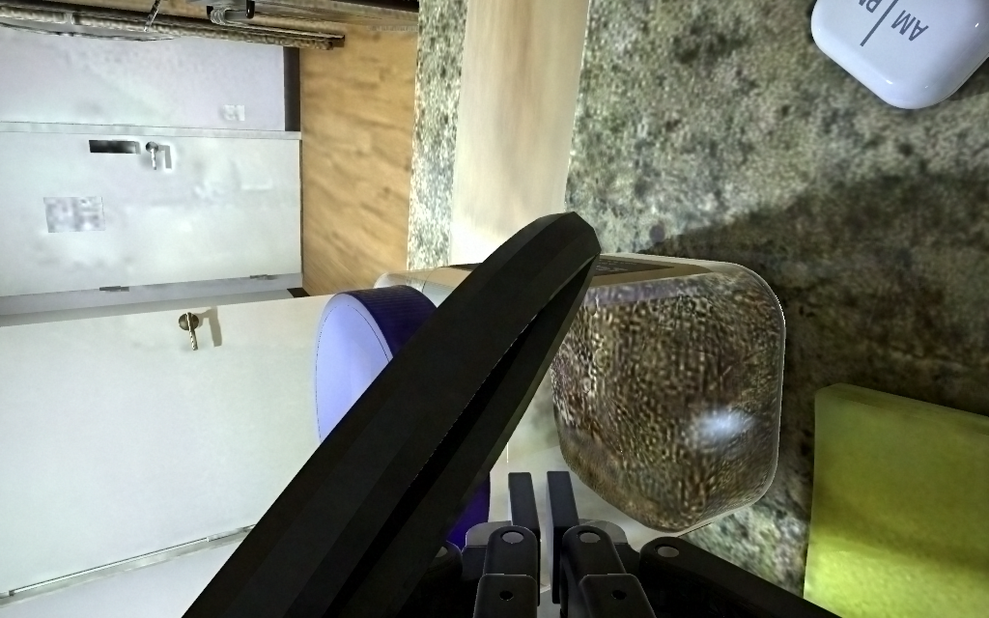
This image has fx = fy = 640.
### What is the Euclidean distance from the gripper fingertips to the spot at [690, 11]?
Roughly 0.237 meters.

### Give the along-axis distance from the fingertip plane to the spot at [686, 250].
Roughly 0.131 meters.

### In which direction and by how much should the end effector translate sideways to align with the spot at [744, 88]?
Right by 0.096 meters.

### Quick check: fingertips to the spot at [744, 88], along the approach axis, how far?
Roughly 0.106 meters.

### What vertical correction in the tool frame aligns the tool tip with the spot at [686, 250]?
Up by 0.068 meters.

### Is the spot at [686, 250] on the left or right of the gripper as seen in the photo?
Right.

